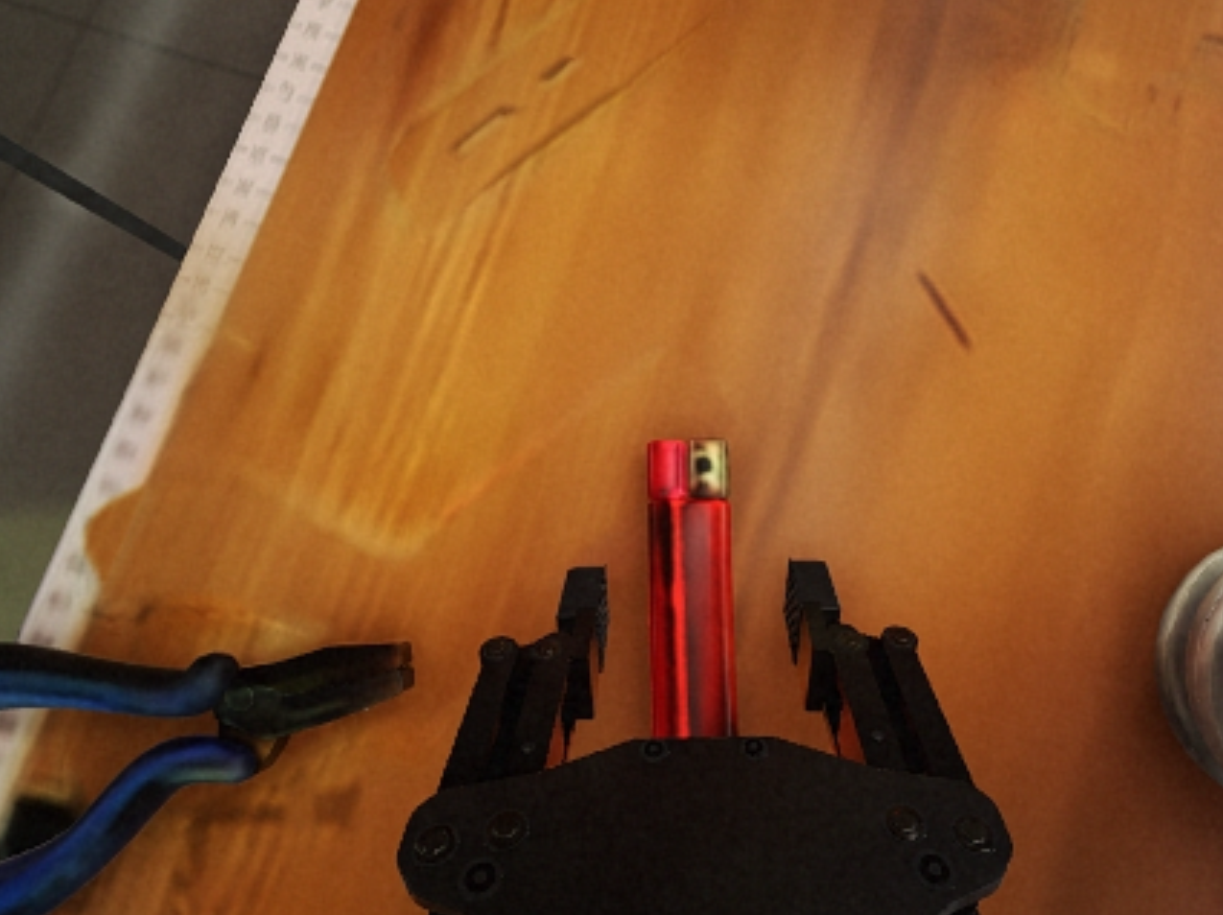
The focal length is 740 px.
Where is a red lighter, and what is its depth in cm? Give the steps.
Location: (677, 602)
Opposite edges: (647, 588), (733, 586)
Size in pixels = √((733 - 647)² + (588 - 586)²) = 86 px
Physical size ≈ 2.1 cm
Distance = focal length × physical size / size in pixels = 740 × 2.1 / 86 = 18.1 cm
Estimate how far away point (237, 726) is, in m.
0.173
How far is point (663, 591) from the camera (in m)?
0.180
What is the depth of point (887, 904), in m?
0.101
